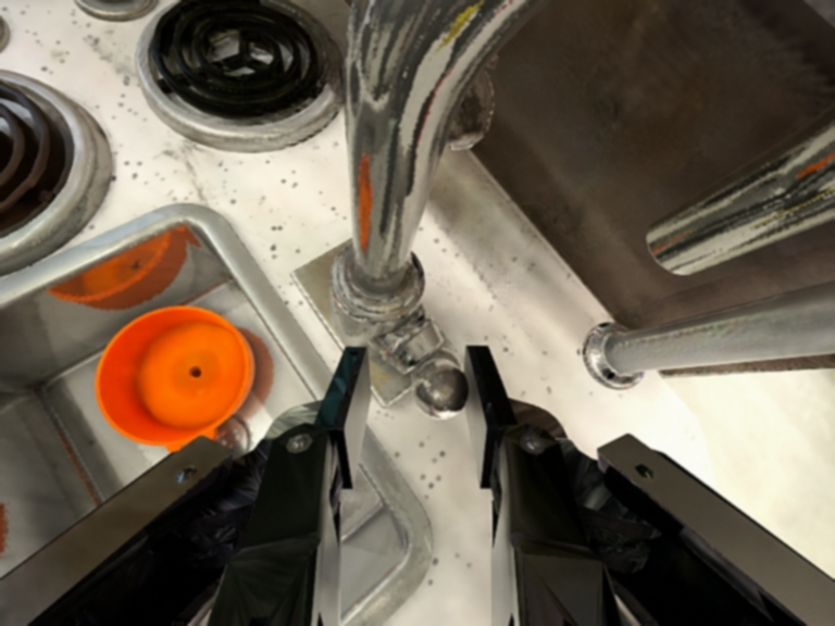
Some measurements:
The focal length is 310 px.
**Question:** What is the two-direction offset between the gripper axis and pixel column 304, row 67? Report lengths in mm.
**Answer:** 80 millimetres to the left, 130 millimetres up

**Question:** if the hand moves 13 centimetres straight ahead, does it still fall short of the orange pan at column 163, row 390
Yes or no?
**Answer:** No

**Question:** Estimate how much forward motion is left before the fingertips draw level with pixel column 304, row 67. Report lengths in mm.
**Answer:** 185 millimetres

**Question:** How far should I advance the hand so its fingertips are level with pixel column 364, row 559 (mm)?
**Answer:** 13 millimetres

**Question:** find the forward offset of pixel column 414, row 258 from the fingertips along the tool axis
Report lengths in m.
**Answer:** 0.031 metres

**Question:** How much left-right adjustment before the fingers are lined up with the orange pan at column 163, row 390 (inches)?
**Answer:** 7.0 inches to the left

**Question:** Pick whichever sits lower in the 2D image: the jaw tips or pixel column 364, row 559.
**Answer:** Pixel column 364, row 559

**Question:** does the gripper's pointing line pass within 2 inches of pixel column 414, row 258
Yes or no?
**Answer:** Yes

